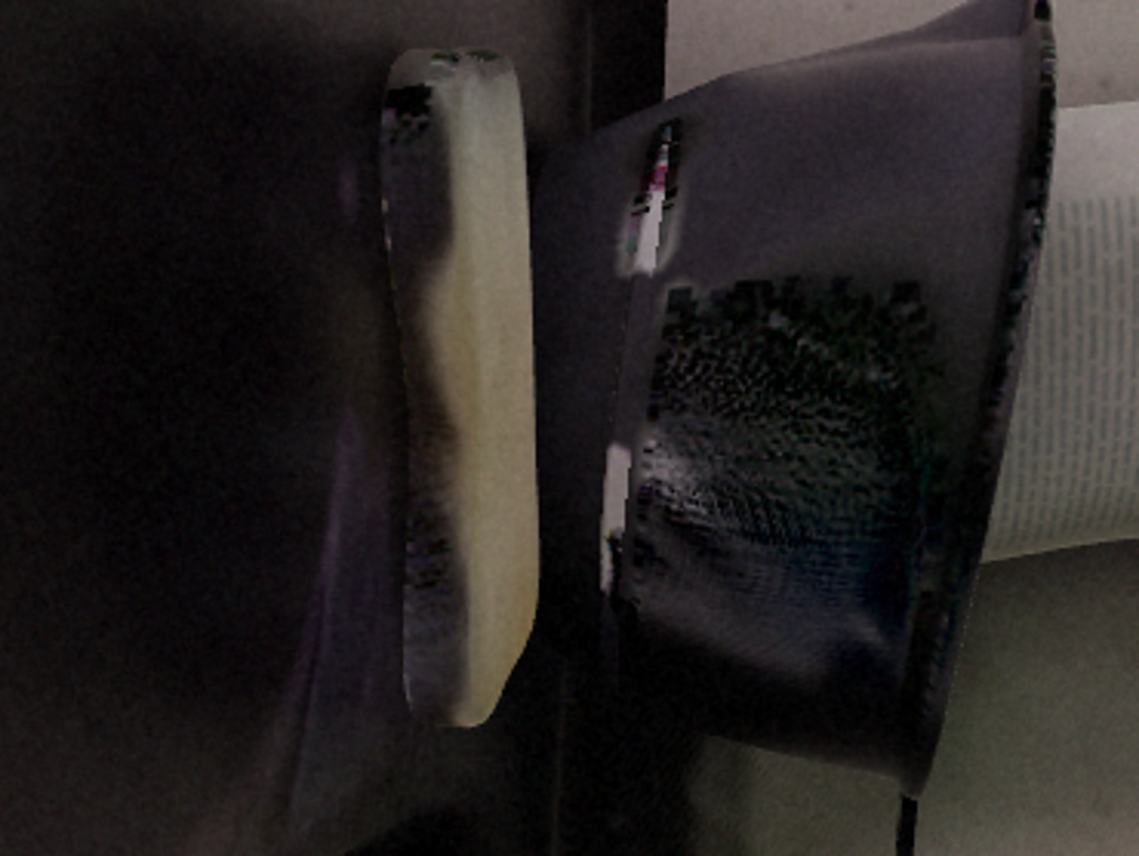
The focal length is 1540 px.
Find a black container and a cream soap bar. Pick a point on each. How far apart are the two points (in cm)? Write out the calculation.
Black container: pixel (801, 595), depth: about 24.1 cm
Cream soap bar: pixel (450, 549), depth: about 19.7 cm
Offset across the image: about 5.1 cm
Depth offset = 24.1 - 19.7 = 4.4 cm
Straight-line distance = sqrt(offset across the image^2 + depth offset^2) = sqrt(5.1^2 + 4.4^2) = 6.7 cm
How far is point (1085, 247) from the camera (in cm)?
27.9
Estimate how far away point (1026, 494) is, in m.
0.299
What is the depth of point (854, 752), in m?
0.268
